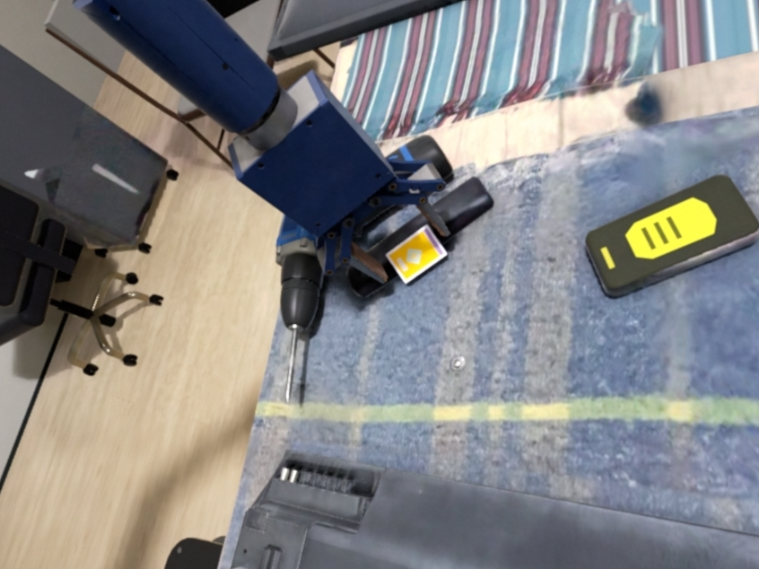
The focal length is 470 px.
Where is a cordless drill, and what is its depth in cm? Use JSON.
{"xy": [307, 265], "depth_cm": 50.8}
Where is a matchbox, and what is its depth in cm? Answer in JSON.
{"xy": [419, 248], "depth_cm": 47.3}
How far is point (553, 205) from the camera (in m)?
0.45
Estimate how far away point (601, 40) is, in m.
0.49
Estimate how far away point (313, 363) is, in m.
0.51
